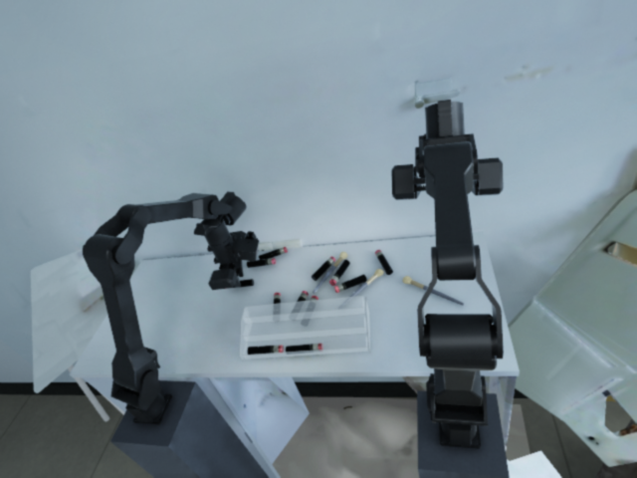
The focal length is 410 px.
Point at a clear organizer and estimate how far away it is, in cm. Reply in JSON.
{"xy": [269, 330], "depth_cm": 95.9}
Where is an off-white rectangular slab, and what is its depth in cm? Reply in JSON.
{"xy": [274, 245], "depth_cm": 119.7}
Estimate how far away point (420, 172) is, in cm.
57.5
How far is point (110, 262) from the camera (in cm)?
71.7
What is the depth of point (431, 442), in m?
0.715
